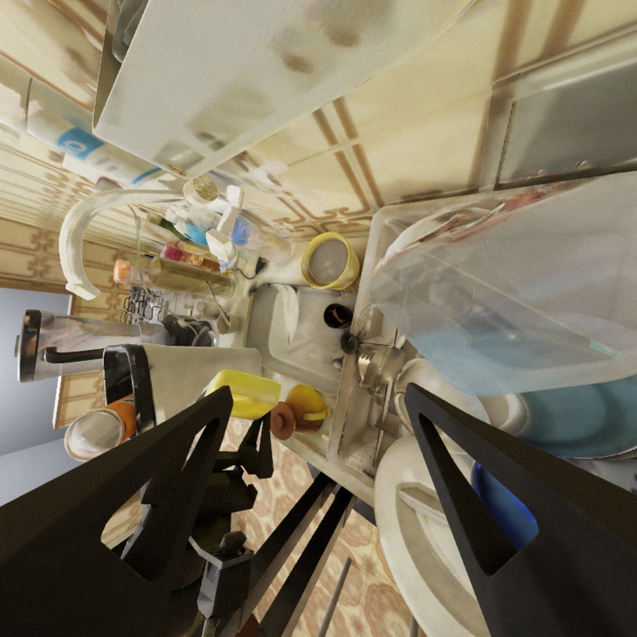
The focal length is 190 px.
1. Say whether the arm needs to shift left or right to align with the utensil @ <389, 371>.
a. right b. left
a
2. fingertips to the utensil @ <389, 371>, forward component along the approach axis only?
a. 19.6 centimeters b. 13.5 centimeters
b
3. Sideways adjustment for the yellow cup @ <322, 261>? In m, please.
right 0.012 meters
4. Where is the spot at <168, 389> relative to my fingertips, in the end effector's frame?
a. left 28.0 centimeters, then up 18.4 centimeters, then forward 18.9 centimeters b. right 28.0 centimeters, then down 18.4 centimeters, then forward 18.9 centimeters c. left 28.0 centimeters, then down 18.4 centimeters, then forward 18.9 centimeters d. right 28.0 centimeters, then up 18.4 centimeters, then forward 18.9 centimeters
c
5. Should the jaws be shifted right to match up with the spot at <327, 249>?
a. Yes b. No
a
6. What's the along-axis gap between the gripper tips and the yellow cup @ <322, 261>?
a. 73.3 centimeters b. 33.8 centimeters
b
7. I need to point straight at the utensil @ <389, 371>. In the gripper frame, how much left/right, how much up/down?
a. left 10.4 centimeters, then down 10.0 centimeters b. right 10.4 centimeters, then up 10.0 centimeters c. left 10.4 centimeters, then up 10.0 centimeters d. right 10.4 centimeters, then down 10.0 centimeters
d
